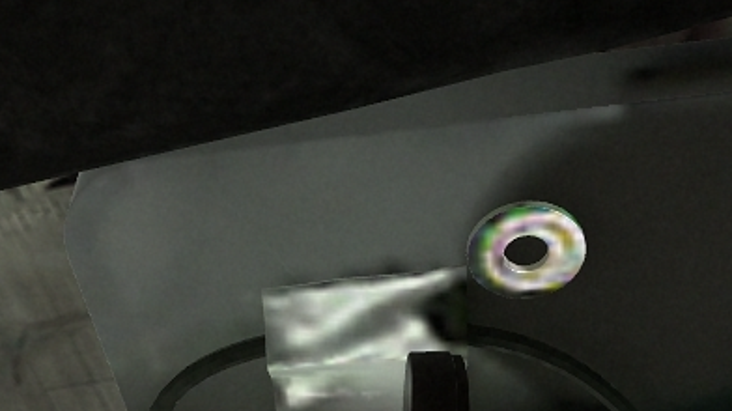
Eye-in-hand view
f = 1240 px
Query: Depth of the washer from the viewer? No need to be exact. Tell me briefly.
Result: Approximately 9 inches.
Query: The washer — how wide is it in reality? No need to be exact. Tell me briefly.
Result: Best guess: 1 inch.
